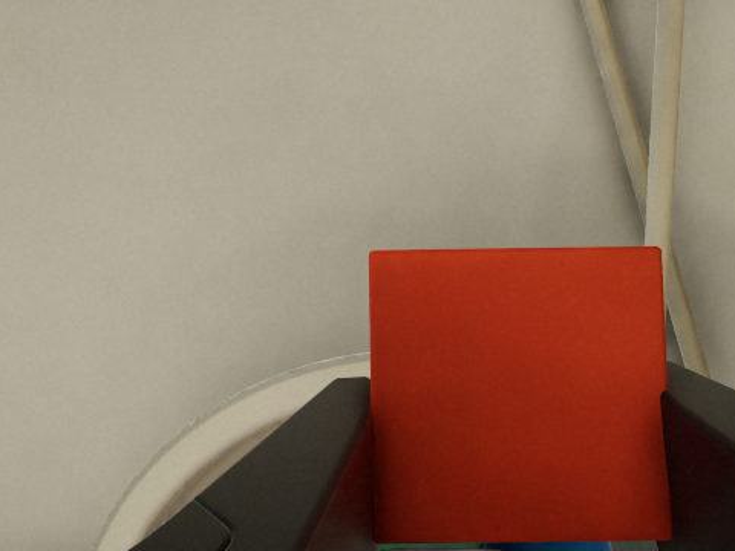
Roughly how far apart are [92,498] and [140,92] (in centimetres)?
11.0

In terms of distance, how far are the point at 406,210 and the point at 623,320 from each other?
0.15 m

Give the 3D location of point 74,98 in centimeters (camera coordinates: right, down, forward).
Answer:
(-7.3, -4.4, 25.2)

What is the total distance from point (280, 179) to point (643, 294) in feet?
0.52

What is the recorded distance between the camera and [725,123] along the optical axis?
22.7 cm

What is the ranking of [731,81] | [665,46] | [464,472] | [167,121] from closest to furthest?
1. [464,472]
2. [665,46]
3. [731,81]
4. [167,121]

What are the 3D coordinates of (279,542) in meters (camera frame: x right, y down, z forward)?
(-0.006, 0.018, 0.069)

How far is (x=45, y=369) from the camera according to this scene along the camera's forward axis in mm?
269

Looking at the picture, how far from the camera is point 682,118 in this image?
229 millimetres

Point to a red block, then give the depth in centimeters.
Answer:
(561,339), 9.8 centimeters

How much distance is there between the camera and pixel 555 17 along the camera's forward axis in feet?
0.75

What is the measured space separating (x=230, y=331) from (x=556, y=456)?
17.0cm

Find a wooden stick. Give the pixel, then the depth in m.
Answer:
[604, 45], 0.223 m

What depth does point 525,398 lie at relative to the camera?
97 millimetres

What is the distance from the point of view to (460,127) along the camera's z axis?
0.780 feet

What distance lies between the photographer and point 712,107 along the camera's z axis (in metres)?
0.23

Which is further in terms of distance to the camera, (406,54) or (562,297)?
(406,54)

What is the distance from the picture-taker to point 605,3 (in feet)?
0.74
